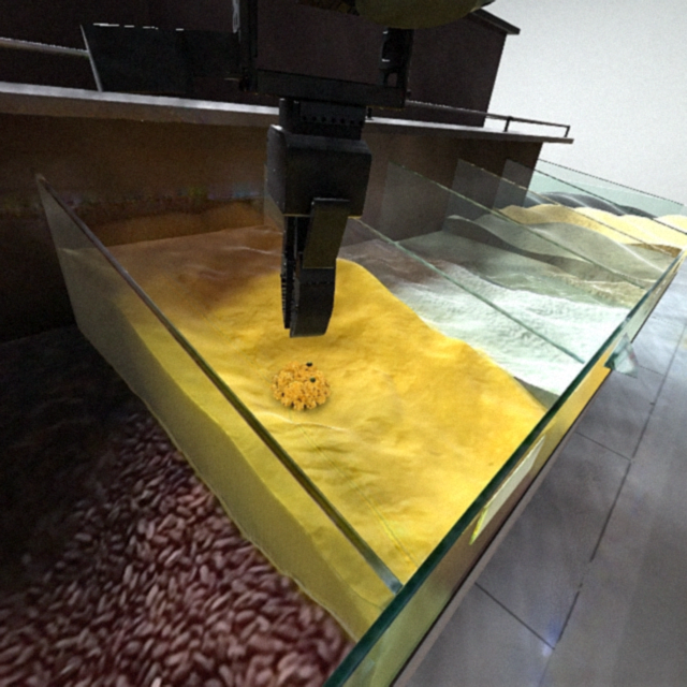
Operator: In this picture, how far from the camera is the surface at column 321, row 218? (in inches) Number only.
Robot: 9.6
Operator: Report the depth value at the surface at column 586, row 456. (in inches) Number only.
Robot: 53.8
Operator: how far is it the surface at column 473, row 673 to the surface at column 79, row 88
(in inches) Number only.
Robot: 47.2
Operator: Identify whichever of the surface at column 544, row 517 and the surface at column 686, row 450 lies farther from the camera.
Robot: surface at column 686, row 450
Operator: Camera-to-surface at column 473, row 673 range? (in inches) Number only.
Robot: 31.4
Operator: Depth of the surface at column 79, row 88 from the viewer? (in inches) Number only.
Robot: 19.6
